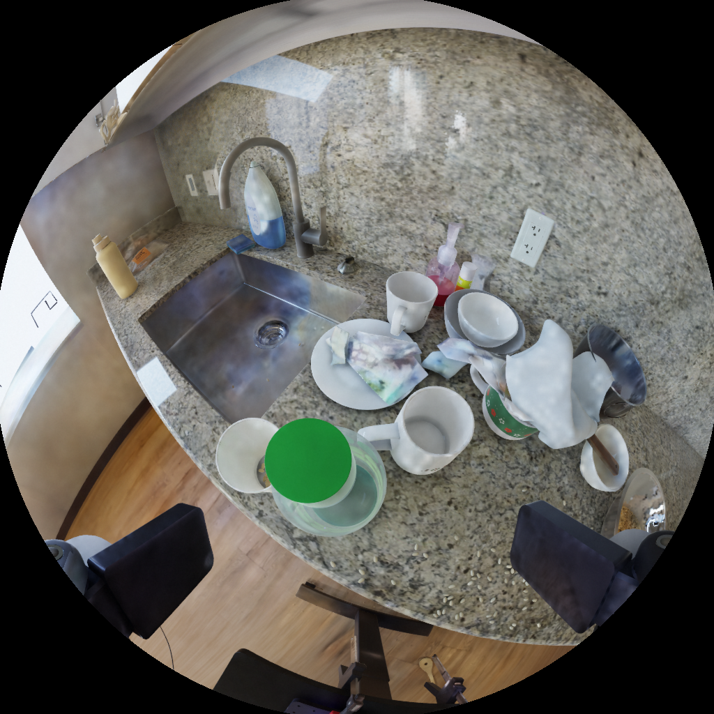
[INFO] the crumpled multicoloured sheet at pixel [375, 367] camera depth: 410 mm
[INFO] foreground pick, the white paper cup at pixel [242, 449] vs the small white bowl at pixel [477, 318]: the white paper cup
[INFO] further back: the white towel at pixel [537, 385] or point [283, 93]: point [283, 93]
